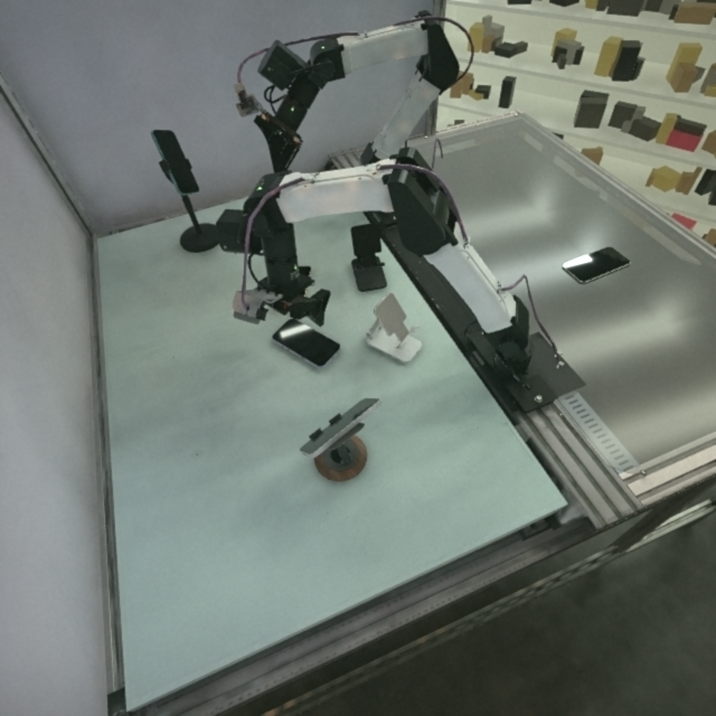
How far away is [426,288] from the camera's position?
1071 millimetres

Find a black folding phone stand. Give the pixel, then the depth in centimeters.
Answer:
(369,264), 106.4 centimeters

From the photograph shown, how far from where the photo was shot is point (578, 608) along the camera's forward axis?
4.404 ft

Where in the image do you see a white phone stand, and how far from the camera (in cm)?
[394,337], 98.3 cm

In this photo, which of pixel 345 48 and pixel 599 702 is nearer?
pixel 345 48

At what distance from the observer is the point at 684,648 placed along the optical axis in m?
1.267

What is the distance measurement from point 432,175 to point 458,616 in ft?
4.050

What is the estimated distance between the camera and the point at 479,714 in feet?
3.968

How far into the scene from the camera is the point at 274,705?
1.250 meters

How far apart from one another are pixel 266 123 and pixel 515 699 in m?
1.527

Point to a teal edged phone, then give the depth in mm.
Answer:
[167,151], 1066 mm

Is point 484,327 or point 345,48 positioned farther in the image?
point 345,48

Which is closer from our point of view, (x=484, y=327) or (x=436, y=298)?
(x=484, y=327)

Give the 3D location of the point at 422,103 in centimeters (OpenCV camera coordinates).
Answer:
(14.5, -57.4, 105.6)

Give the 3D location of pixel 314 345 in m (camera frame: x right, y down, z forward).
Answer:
(-0.090, -0.027, 0.981)

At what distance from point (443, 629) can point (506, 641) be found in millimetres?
273

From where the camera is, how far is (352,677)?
111.6 centimetres

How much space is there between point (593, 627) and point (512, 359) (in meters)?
0.969

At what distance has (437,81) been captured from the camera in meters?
1.007

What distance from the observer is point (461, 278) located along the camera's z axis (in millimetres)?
736

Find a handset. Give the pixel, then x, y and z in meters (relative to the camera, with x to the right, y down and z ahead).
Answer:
(592,269), at (0.533, -0.202, 1.065)
